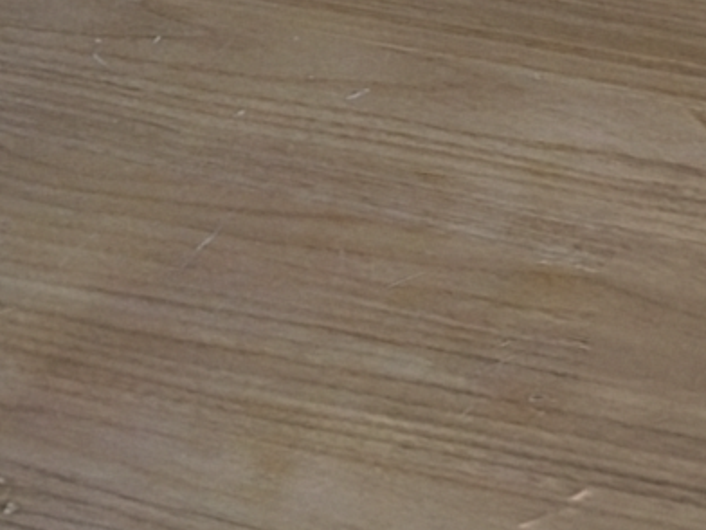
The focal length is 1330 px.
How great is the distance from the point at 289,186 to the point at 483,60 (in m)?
0.092

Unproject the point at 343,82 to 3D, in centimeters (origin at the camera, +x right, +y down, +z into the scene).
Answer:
(-0.3, -6.8, 50.0)

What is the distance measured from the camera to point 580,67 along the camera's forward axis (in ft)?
1.621

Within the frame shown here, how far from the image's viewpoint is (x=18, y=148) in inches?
19.45

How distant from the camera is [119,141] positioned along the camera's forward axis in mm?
492

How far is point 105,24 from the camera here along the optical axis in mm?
531

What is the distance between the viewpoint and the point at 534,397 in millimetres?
408

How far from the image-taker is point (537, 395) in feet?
1.341

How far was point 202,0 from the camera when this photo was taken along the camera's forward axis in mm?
534

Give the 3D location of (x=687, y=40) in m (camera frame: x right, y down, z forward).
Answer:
(0.127, -0.086, 0.498)

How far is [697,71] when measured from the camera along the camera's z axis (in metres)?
0.488

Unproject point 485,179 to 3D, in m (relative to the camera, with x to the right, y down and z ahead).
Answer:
(0.047, -0.030, 0.465)

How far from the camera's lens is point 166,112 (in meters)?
0.499

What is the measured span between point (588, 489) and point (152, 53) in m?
0.244
